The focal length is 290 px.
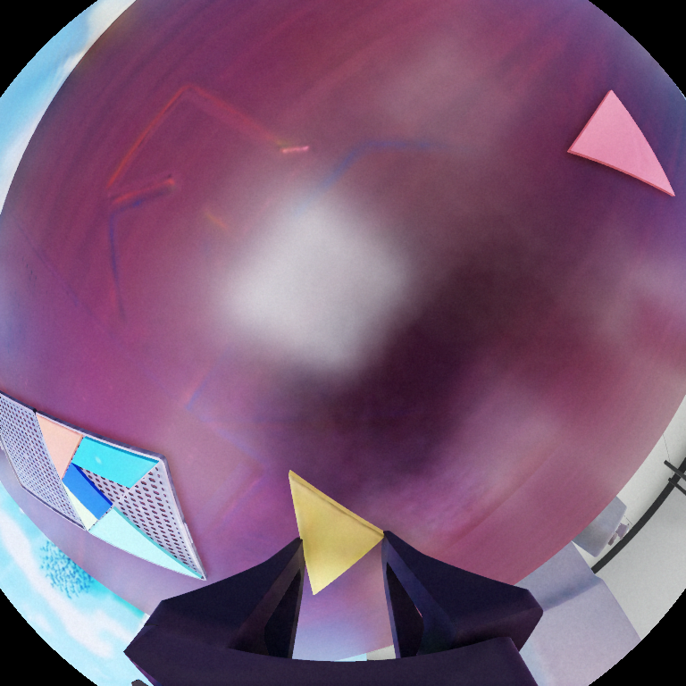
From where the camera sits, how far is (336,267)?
119 mm

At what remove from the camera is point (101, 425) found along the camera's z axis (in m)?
0.14

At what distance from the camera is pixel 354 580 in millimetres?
173

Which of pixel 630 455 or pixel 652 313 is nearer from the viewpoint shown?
pixel 652 313

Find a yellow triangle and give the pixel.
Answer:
[319,525]

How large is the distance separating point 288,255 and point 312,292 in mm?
19

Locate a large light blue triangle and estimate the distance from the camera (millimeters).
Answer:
[143, 545], 166 millimeters

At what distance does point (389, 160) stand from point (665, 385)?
0.930 ft

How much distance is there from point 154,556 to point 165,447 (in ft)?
0.47

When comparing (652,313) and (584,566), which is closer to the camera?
(652,313)

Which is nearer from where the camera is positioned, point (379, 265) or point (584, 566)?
point (379, 265)

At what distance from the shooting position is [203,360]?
12.9 cm

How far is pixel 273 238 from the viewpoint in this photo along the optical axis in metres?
0.12

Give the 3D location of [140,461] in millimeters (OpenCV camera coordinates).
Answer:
(-126, 74, 140)

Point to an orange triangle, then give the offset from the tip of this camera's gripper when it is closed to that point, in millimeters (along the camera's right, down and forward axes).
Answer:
(62, 437), offset (-214, -13, 39)

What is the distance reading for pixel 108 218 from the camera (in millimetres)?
110

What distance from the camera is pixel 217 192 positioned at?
11.0cm

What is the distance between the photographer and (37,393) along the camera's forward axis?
0.451 ft

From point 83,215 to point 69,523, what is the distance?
338mm

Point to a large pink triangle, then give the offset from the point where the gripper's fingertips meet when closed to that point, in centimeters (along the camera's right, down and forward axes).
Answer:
(603, 146), offset (15.4, -20.1, -0.8)

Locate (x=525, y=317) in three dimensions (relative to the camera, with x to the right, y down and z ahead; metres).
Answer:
(0.090, -0.013, 0.123)

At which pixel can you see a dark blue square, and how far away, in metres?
(87,492), 0.153 metres

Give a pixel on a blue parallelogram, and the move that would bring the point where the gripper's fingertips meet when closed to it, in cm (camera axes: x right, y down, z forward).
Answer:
(119, 472), offset (-15.4, 0.4, 4.3)
